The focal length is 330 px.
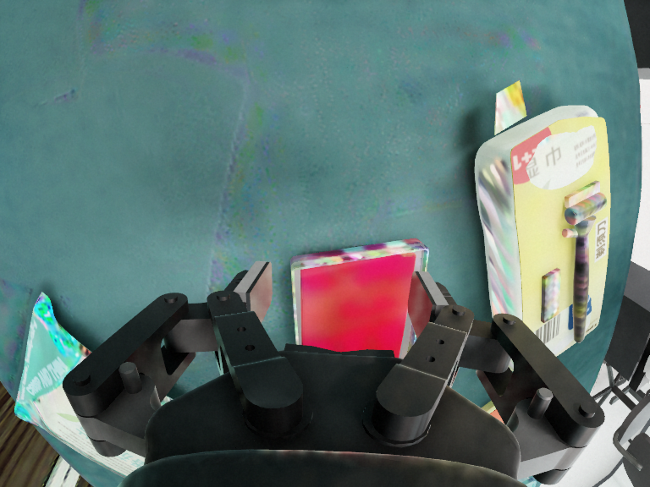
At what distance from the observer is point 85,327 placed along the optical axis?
0.640ft

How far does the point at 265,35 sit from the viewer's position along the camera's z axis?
151mm

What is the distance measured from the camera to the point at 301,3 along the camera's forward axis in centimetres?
14.7

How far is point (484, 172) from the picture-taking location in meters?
0.173

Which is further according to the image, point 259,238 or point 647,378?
point 647,378

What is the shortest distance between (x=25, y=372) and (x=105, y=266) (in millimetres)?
157

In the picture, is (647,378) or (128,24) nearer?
(128,24)

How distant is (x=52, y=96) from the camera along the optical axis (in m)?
0.140

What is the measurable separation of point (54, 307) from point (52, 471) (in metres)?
0.437

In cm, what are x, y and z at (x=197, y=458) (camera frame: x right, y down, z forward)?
(-1.4, 2.3, 2.8)

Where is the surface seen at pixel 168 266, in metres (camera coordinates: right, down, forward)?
(-0.099, 0.015, 0.189)

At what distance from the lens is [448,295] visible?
0.131 metres

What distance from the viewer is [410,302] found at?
0.149 m

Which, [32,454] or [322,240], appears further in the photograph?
[32,454]

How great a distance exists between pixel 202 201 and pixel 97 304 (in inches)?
4.50

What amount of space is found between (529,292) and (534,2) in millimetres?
207

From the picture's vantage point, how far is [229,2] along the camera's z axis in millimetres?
142
